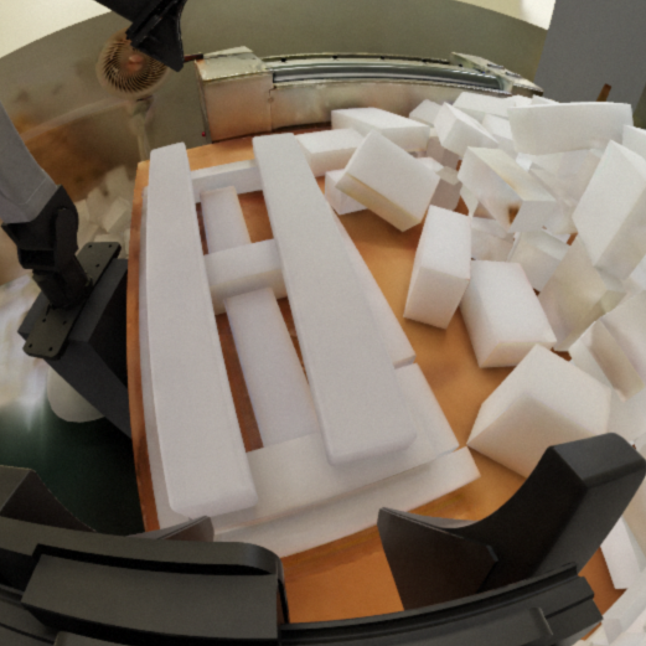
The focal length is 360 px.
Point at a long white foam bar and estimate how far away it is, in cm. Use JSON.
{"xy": [361, 409], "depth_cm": 25.1}
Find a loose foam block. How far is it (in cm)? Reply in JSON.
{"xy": [616, 347], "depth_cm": 21.7}
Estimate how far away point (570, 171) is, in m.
0.382
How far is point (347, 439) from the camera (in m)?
0.240
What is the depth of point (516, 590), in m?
0.033
